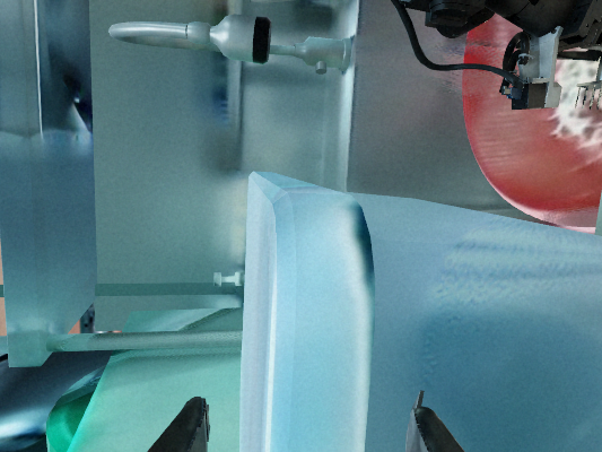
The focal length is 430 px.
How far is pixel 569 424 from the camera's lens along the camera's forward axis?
139 millimetres

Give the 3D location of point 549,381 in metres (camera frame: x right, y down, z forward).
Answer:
(0.076, 0.048, 0.135)

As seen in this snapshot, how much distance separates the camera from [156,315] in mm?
764

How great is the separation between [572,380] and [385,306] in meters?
0.07

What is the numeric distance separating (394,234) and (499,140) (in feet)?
1.82

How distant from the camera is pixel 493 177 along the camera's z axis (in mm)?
590

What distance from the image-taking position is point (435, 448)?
0.08m

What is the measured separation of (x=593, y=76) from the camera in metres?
0.61

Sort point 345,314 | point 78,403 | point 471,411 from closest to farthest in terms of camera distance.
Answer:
point 345,314, point 471,411, point 78,403

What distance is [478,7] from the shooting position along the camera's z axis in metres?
0.48

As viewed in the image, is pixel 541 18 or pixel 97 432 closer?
pixel 97 432

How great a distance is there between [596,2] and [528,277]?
50.4 cm

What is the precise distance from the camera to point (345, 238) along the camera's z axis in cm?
10.8

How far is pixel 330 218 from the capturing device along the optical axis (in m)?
0.11

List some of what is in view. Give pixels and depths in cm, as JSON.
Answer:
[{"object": "tap", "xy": [229, 37], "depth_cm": 40.8}]

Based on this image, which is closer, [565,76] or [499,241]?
[499,241]

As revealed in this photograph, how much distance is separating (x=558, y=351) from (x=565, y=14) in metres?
0.52

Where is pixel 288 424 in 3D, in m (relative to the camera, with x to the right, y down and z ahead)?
(-0.003, 0.048, 0.104)
